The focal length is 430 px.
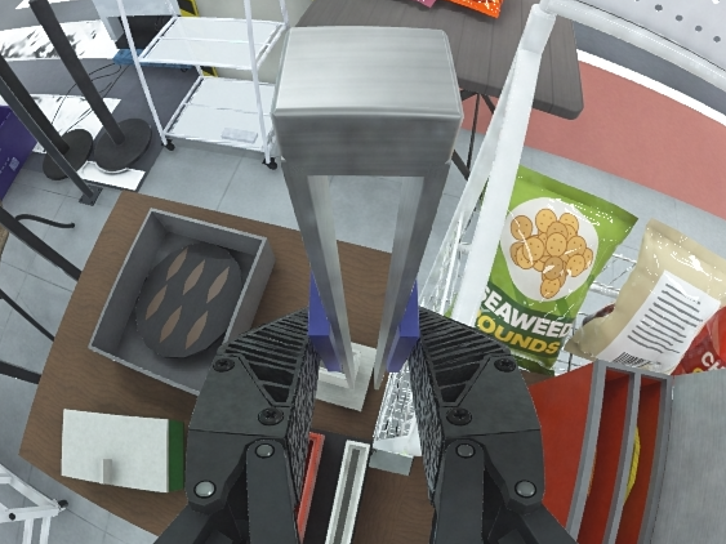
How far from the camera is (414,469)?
1.357 feet

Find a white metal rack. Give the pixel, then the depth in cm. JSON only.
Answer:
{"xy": [185, 44], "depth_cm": 128.8}

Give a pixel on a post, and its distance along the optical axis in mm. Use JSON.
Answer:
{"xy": [119, 152], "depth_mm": 1628}

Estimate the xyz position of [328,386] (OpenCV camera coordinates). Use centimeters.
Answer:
(-3.7, 12.1, 44.1)

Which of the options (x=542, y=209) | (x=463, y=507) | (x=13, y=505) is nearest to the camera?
(x=463, y=507)

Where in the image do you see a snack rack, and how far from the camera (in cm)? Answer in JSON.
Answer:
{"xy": [629, 23], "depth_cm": 20.2}

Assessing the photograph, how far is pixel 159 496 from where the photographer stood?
0.390 m

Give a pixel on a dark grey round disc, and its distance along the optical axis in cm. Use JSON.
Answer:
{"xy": [195, 311], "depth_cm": 45.4}

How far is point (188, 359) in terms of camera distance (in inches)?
17.59

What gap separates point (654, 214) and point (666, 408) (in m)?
1.770

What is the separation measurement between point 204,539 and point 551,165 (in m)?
1.890

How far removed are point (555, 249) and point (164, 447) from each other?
434 millimetres

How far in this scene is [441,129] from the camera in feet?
0.137

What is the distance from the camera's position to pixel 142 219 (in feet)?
1.707

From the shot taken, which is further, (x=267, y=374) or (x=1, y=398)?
(x=1, y=398)

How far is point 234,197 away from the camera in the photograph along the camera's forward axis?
1579 millimetres

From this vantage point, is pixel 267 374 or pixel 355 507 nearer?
pixel 267 374

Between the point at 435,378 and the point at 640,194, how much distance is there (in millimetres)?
2023

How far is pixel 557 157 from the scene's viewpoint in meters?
1.698

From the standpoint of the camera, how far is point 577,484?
24.5 centimetres

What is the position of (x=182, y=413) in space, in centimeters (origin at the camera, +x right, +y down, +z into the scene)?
(-20.1, 15.8, 42.9)
